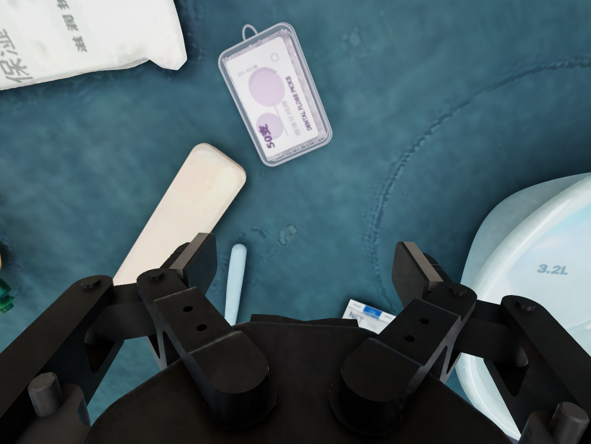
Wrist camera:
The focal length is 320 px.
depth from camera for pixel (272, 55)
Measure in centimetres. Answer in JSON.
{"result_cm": 23.5}

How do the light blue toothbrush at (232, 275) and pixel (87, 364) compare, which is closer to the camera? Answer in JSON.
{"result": "pixel (87, 364)"}

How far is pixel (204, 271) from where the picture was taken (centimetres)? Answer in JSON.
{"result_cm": 13.4}

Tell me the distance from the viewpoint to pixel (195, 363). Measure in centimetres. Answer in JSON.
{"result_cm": 6.5}

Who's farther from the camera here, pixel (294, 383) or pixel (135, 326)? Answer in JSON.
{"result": "pixel (135, 326)"}

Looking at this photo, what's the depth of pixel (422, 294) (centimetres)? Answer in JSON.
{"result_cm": 11.4}

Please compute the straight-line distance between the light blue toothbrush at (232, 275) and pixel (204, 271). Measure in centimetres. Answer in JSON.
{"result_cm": 19.2}

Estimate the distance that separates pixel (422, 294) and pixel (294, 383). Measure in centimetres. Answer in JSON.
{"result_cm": 6.5}

